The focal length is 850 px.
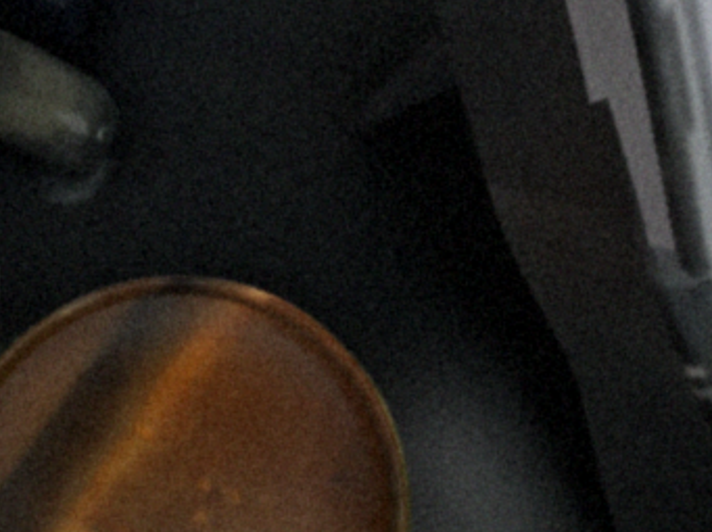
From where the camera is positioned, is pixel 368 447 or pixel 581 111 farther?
pixel 368 447

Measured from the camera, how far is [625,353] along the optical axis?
0.104 metres

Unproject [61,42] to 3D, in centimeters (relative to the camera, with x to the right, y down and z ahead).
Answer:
(-5.9, -4.5, 16.8)

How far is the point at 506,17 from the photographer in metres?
0.088

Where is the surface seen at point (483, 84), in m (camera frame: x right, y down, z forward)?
(0.014, -0.020, 0.098)

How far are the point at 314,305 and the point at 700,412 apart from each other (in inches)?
2.95

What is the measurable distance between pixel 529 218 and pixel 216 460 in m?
0.063

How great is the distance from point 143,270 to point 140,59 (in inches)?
1.76

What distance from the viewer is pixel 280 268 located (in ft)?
0.519

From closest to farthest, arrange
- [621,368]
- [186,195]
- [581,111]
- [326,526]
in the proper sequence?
[581,111] < [621,368] < [326,526] < [186,195]

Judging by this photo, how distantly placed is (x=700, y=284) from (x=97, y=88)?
0.109 metres

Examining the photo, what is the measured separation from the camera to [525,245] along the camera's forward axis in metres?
0.108

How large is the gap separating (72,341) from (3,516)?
0.029 metres

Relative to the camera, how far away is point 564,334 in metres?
0.117

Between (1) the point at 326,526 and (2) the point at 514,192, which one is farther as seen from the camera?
(1) the point at 326,526

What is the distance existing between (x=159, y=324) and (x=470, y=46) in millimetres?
69

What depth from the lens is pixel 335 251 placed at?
16.1 cm

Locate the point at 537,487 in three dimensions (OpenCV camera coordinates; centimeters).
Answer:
(3.1, 3.9, 15.1)

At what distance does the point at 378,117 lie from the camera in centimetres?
15.8

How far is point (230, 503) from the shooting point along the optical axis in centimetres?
13.0

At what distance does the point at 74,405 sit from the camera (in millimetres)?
132

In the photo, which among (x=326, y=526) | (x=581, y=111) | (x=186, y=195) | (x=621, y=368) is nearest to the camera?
(x=581, y=111)

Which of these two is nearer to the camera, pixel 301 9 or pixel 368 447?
pixel 368 447
